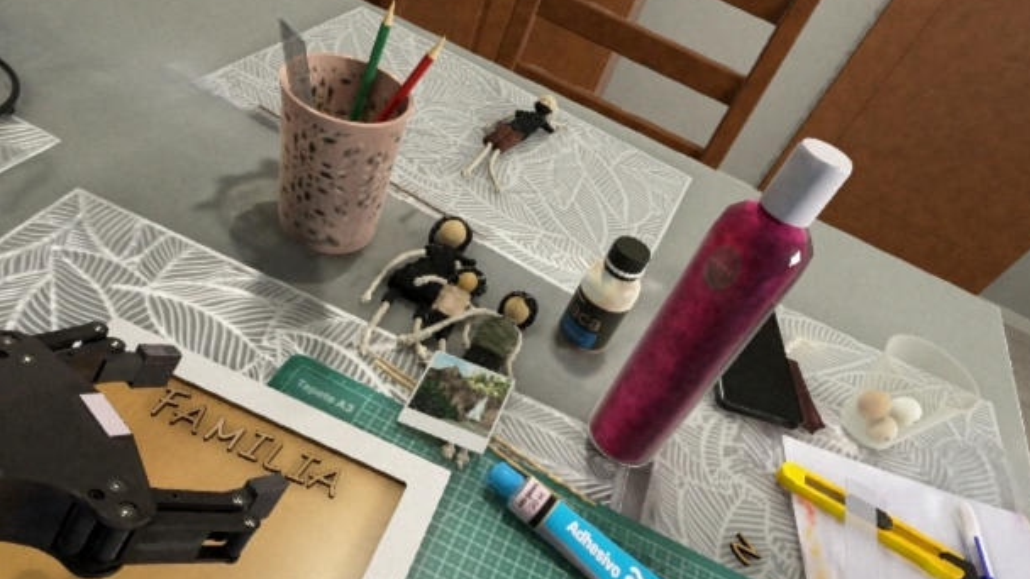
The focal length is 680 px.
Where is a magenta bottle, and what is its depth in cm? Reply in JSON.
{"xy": [681, 364], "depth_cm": 40.9}
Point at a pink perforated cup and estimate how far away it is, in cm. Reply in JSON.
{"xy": [348, 159], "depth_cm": 46.9}
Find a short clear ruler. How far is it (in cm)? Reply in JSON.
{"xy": [290, 53], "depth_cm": 43.5}
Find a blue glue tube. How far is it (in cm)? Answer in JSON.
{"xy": [585, 540], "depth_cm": 41.2}
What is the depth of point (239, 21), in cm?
73.6
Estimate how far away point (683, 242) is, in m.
0.697
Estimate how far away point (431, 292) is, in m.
0.525
